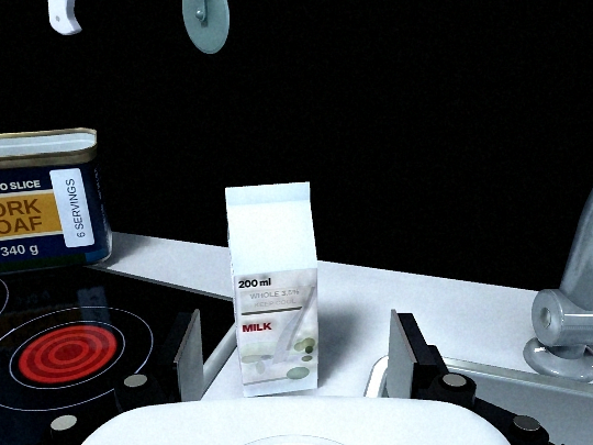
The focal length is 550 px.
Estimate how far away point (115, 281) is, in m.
0.370
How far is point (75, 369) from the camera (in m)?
0.290
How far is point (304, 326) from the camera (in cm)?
26.1
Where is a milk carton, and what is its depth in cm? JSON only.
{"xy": [287, 337], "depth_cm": 26.2}
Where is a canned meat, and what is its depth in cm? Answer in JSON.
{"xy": [60, 214], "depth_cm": 36.5}
